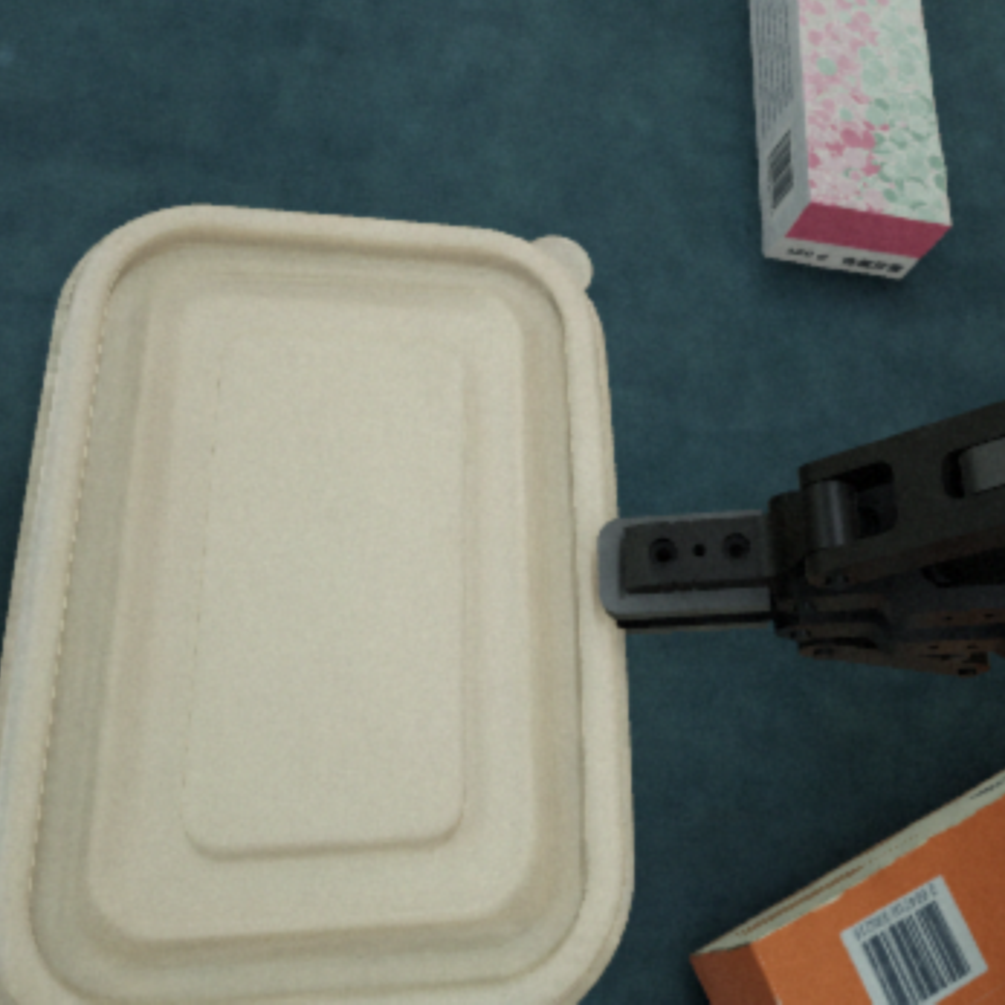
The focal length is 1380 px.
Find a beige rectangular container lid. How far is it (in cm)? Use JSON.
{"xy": [314, 508], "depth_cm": 30.2}
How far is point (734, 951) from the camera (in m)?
0.377
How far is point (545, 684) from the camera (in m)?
0.301
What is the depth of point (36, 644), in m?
0.276
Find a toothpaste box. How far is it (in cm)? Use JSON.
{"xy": [806, 15], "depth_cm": 55.0}
